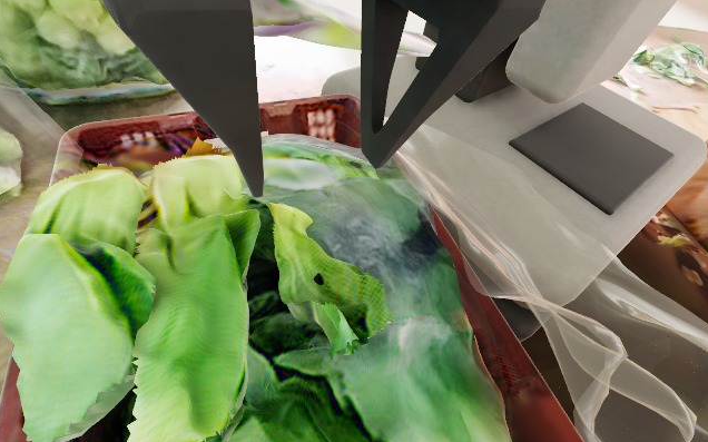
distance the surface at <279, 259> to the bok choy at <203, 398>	8.7 centimeters
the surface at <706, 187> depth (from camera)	59.7 centimeters
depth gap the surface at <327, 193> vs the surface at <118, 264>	11.9 centimeters
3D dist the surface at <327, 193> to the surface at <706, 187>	78.8 centimeters
